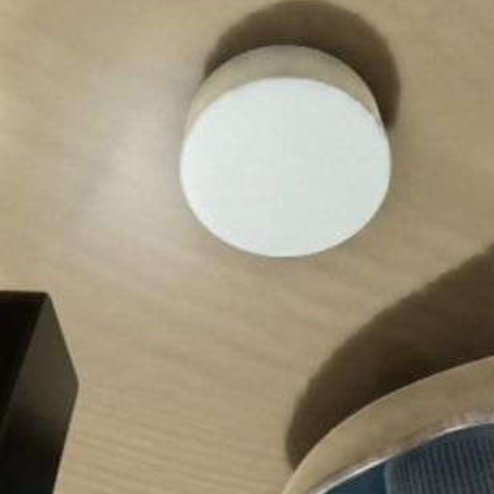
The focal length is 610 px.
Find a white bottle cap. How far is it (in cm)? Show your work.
Location: (324, 161)
Endpoints: (285, 44), (285, 256)
Size in pixels = 256 − 44 = 212 px
Physical size ≈ 4.6 cm
Depth = focal length × physical size ÷ size in pixels = 610 × 4.6 ÷ 212 = 13.2 cm
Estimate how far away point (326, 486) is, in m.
0.154
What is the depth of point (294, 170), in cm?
12.4
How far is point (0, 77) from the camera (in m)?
0.130
